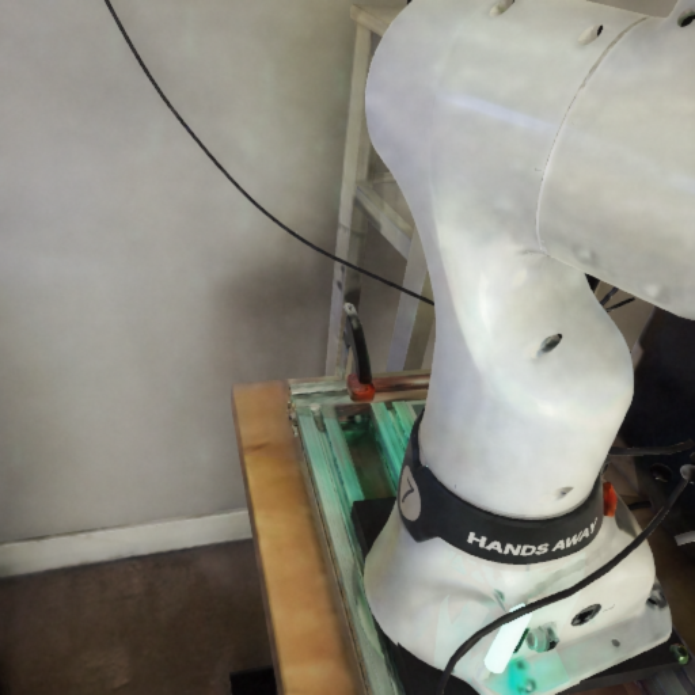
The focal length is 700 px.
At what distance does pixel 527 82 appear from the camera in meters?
0.29

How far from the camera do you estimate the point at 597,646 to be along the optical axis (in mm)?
479

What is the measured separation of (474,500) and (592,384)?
9.4cm

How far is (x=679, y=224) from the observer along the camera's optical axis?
258 millimetres

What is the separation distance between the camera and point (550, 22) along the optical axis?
0.962ft

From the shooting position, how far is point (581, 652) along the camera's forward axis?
47.5cm

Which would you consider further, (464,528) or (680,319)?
(680,319)

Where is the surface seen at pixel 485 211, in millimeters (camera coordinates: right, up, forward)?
(63, 62, 319)

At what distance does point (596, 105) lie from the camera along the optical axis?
0.27 metres

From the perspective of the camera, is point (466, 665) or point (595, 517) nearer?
point (595, 517)

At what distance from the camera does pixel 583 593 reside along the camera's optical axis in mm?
442

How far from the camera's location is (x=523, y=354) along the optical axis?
349 millimetres

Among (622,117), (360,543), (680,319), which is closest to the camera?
(622,117)

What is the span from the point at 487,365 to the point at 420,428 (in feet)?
0.34

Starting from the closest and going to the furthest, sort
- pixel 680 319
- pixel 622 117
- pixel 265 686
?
pixel 622 117 < pixel 680 319 < pixel 265 686

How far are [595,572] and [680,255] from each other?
0.766 feet

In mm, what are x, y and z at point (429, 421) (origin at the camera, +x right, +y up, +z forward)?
(48, -43, 409)

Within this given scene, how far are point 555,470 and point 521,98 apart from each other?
18.9cm

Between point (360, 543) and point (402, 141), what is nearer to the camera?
point (402, 141)

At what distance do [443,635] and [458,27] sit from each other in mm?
354

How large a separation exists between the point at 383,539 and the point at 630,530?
168mm

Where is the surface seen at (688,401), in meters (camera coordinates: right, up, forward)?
(0.287, -0.045, 0.592)

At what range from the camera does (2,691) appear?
110.1cm
